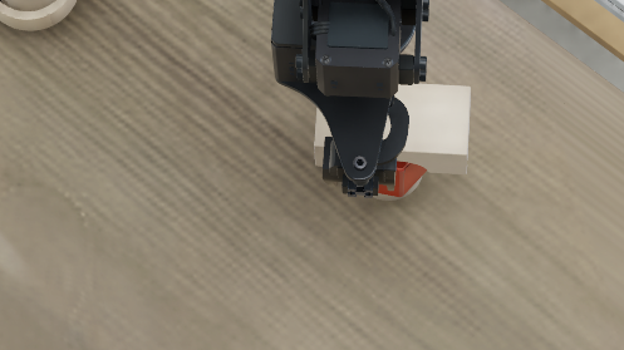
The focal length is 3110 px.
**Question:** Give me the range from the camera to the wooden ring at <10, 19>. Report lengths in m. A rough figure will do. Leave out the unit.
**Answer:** 1.4

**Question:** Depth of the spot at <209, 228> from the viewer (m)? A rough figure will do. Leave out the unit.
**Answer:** 1.4

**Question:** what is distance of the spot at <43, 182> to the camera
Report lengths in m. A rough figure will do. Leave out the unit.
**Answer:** 1.4

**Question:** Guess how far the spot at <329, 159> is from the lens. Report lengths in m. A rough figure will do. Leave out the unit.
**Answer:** 1.2

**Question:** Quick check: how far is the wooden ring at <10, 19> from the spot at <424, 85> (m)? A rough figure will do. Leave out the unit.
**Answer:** 0.2

